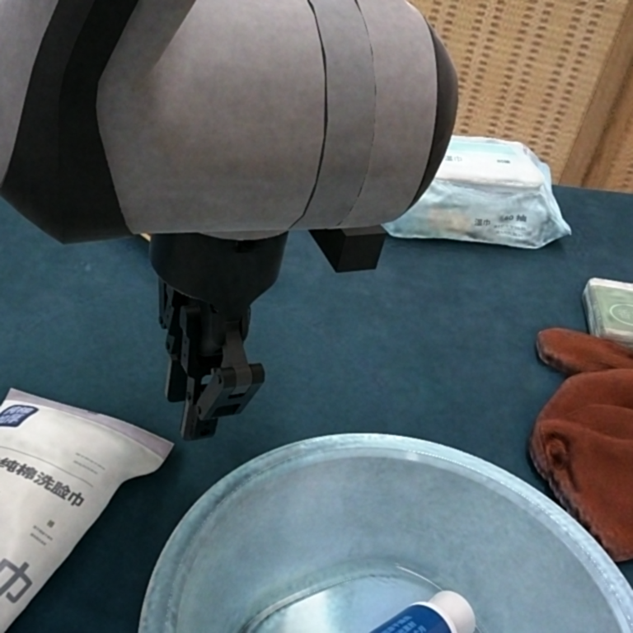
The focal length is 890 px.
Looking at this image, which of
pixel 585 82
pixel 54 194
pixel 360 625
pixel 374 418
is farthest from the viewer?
pixel 585 82

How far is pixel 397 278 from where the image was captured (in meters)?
0.791

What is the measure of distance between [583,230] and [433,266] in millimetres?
187

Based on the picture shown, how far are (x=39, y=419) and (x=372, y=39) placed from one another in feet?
1.173

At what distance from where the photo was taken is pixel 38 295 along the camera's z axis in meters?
0.705

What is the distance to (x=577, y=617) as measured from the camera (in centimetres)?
49.5

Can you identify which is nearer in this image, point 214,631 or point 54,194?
point 54,194

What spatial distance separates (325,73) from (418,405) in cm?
40.3

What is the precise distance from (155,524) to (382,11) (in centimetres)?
36.1

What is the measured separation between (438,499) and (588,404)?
0.182 metres

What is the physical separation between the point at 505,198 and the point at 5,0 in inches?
23.69

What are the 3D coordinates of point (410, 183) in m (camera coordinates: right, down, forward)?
(0.036, -0.051, 0.341)

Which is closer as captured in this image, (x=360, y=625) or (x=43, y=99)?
(x=43, y=99)

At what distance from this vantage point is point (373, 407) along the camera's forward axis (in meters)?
0.669

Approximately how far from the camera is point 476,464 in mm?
534

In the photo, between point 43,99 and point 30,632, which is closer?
point 43,99

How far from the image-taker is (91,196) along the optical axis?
11.68 inches

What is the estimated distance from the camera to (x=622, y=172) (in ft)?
4.189

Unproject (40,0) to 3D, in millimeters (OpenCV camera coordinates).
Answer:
(-80, -91, 258)

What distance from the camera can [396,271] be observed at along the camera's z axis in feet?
2.620

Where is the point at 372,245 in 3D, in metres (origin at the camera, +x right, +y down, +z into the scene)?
(0.030, -0.039, 0.488)

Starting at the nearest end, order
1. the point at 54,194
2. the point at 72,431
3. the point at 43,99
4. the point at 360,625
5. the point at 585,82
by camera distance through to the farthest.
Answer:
the point at 43,99, the point at 54,194, the point at 360,625, the point at 72,431, the point at 585,82

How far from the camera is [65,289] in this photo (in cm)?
71.5
